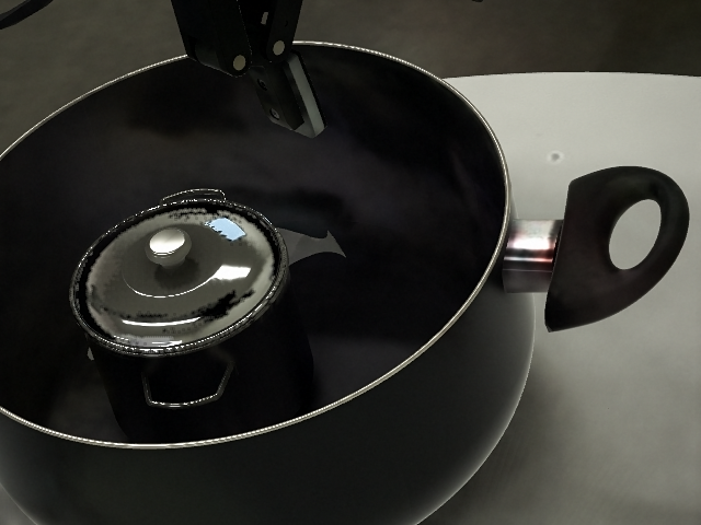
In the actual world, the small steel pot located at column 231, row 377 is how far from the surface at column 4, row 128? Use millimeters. Approx. 1550 mm
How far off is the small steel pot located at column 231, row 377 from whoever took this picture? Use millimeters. Approx. 1099 mm
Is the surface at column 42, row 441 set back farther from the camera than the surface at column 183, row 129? No
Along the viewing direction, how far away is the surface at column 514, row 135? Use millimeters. Approx. 1272 mm
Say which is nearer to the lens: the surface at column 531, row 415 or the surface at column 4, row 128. The surface at column 531, row 415
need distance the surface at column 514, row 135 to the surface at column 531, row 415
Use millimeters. Approx. 189 mm
